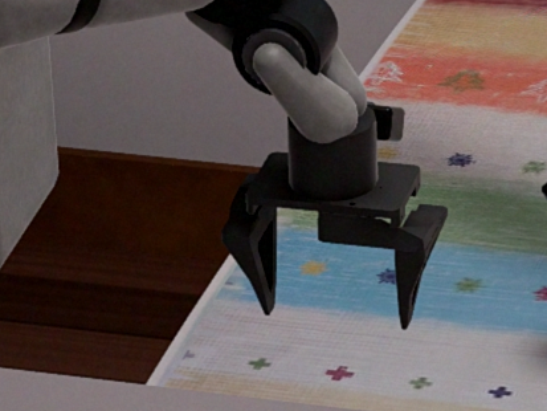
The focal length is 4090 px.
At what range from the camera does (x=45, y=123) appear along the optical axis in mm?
2935

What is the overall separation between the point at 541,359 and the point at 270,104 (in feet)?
5.437

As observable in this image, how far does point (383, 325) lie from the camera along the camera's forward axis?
9.793ft

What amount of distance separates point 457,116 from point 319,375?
1.389ft

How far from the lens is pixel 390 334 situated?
2.972 meters

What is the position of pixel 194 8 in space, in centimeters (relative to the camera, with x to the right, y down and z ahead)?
(-4.9, -12.2, 254.1)

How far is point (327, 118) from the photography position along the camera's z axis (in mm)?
2579

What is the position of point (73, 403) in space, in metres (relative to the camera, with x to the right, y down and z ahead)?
(-0.061, 0.060, 1.239)

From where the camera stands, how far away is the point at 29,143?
2.903m

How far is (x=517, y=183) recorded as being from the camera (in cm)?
317.4

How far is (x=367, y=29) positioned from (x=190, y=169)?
28.1 cm

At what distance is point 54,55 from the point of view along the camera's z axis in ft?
15.141

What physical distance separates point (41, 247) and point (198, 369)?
1.782 metres

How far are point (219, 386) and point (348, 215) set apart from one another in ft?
1.140

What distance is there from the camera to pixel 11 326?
178.95 inches

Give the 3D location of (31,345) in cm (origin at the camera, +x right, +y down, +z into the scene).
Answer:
(-26.7, 15.4, 450.6)

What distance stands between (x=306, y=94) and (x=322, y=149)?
0.042 m

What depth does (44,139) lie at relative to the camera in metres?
2.936
